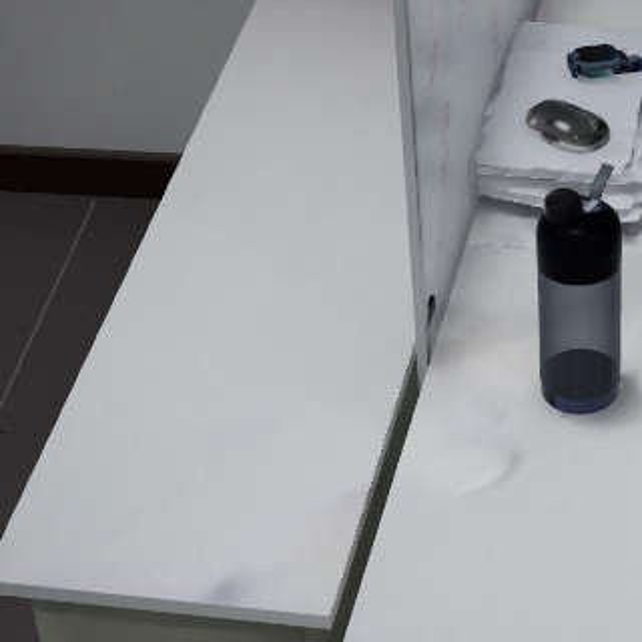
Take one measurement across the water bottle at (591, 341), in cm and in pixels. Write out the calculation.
Actual size: about 7.4 cm
Endpoints: (540, 341), (621, 341)
Size in the image = 621 - 540 = 81 px
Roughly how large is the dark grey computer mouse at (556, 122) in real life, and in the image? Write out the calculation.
Actual size: about 9.3 cm
Endpoints: (528, 110), (607, 144)
Size in the image = sqrt((607 - 528)^2 + (144 - 110)^2) = 86 px
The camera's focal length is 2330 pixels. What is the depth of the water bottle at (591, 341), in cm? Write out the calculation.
Depth = focal length * actual size / size in the image = 2330 * 7.4 / 81 = 212.9 cm
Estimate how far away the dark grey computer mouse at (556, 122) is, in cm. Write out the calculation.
Depth = focal length * actual size / size in the image = 2330 * 9.3 / 86 = 252.0 cm
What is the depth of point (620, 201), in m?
2.373
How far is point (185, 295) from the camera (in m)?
2.310
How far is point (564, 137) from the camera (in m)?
2.382
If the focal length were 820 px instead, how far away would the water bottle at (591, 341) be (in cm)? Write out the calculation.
Depth = focal length * actual size / size in the image = 820 * 7.4 / 81 = 74.9 cm
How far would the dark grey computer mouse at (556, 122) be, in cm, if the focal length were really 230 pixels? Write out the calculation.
Depth = focal length * actual size / size in the image = 230 * 9.3 / 86 = 24.9 cm
